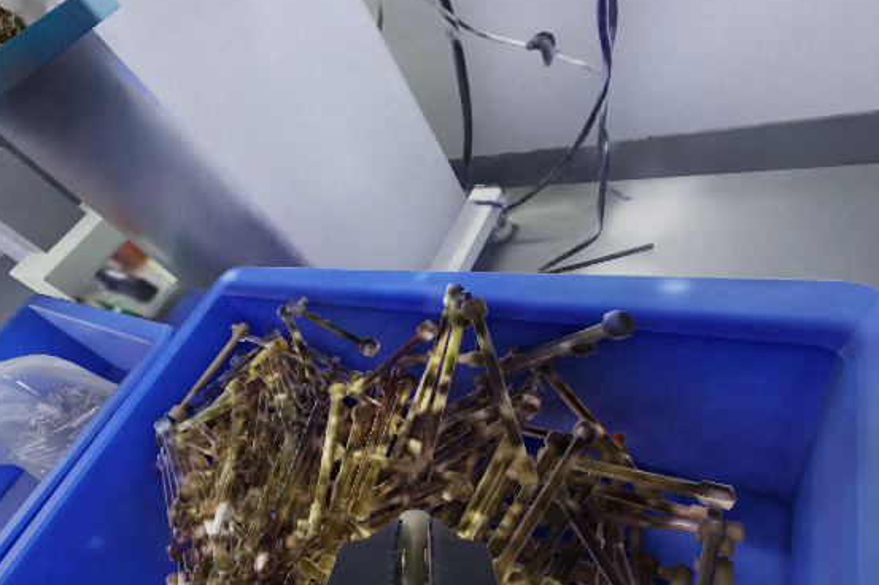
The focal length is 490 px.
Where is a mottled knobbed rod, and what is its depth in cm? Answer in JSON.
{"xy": [407, 442], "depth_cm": 22.3}
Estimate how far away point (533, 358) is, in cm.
23.0
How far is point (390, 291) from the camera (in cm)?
28.8
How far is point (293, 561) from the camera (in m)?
0.278
